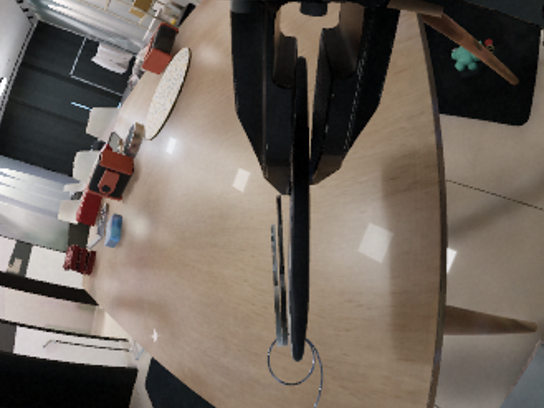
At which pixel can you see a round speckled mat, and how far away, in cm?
(181,68), 56.5 cm

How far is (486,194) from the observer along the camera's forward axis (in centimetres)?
77.4

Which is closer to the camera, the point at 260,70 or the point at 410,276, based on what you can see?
the point at 260,70

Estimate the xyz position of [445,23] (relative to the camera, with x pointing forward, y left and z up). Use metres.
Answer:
(0.530, -0.352, 0.361)

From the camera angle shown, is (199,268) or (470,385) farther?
(470,385)

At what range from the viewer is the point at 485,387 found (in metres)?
0.639

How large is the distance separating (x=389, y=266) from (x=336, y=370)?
6.9 cm

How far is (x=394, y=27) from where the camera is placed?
0.209 feet

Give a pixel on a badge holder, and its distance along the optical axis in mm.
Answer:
[296, 253], 93 mm

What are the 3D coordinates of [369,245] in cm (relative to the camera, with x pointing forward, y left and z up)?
(17.7, -5.4, -2.3)

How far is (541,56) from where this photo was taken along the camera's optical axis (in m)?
0.665

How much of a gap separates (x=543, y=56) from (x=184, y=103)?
38.81 inches

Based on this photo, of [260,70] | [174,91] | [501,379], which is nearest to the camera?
[260,70]

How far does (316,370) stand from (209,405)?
1.743m

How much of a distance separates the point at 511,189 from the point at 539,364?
1.649ft

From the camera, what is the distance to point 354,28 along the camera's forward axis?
66 millimetres

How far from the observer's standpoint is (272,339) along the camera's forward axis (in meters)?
0.220

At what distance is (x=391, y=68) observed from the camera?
19.0cm

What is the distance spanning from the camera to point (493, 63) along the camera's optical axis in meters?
0.645
